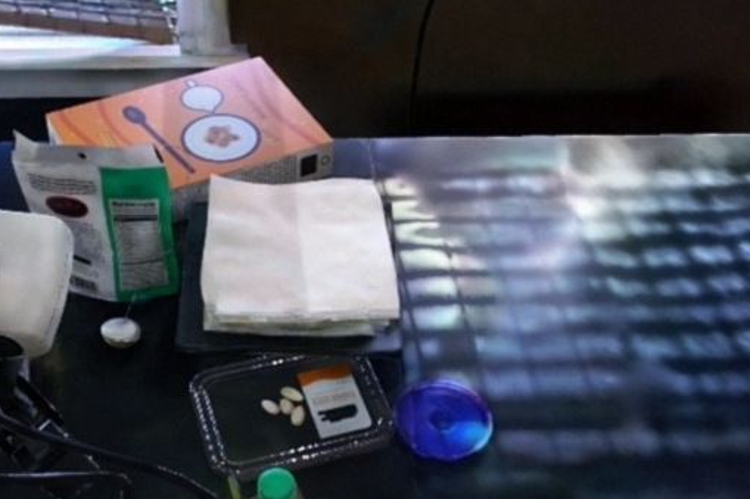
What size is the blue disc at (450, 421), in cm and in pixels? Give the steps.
Actual size ~ 8.9 cm
Edges: (395, 421), (492, 421)
Apparent size = 492 - 395 = 97 px
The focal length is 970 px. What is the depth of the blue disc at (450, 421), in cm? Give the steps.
Distance from the camera = focal length * actual size / apparent size = 970 * 8.9 / 97 = 89.0 cm
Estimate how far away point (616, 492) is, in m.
0.851
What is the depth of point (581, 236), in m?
1.081
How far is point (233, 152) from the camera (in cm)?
110.6
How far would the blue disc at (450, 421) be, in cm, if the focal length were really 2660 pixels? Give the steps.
Distance from the camera = focal length * actual size / apparent size = 2660 * 8.9 / 97 = 244.1 cm
